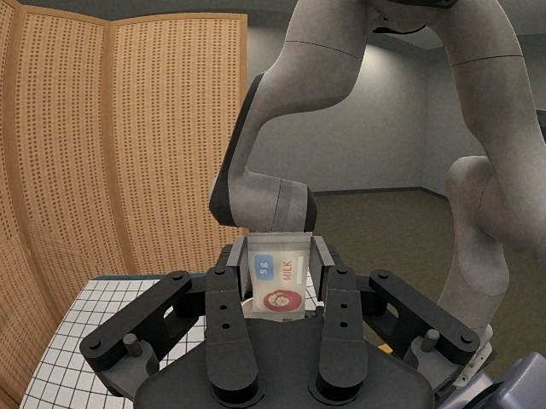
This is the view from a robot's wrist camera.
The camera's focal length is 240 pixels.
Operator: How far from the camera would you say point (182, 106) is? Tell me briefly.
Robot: The depth of point (182, 106) is 1005 mm.
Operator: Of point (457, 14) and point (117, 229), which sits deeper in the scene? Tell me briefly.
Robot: When point (457, 14) and point (117, 229) are compared by camera distance, the farther is point (117, 229).
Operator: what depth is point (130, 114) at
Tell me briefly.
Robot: Relative to the camera, point (130, 114) sits at a depth of 936 mm.
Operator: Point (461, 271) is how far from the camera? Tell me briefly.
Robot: In this image, the depth of point (461, 271) is roughly 276 mm.
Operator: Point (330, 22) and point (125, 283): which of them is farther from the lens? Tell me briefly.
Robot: As for point (330, 22) and point (125, 283), the farther away is point (125, 283).
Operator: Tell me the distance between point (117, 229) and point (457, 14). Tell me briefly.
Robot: Measured point to point, point (117, 229) and point (457, 14) are 1375 mm apart.
